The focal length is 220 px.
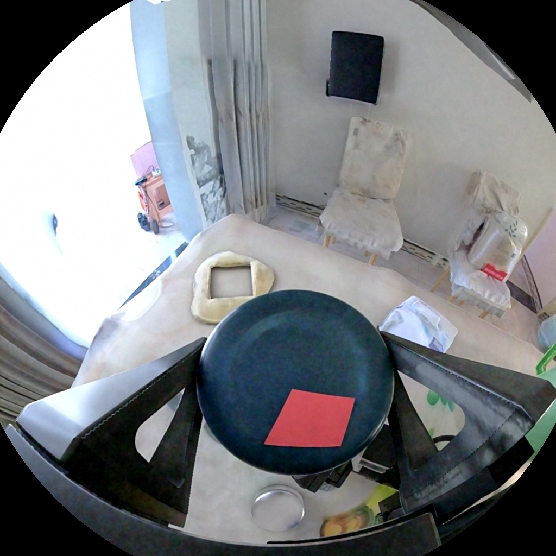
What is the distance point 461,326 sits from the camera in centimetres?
34.3

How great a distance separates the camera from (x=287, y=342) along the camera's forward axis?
71mm

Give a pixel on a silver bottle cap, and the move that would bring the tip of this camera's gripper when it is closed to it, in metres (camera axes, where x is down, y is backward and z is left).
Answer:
[285, 510], offset (0.260, -0.068, -0.003)

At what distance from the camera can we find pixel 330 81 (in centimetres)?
87.5

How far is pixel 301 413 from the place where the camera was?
5.5 cm

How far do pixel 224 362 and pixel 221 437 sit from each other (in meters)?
0.025

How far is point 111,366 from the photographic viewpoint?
29.8cm

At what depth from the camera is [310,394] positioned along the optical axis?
0.058 meters

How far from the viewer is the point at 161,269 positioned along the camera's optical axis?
4.863 feet

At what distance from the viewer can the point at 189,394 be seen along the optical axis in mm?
69

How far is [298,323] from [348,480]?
12.39 inches

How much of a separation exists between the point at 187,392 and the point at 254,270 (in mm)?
359

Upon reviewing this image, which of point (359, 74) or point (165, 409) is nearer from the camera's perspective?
point (165, 409)

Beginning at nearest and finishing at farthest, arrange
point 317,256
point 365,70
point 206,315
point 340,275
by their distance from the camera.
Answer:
point 206,315 → point 340,275 → point 317,256 → point 365,70

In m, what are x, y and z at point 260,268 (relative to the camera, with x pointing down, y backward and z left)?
(-0.019, -0.429, 0.034)

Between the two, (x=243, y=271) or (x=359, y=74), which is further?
(x=359, y=74)

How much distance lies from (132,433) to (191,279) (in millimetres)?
424

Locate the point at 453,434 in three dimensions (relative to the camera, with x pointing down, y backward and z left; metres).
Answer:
(0.271, -0.214, -0.305)
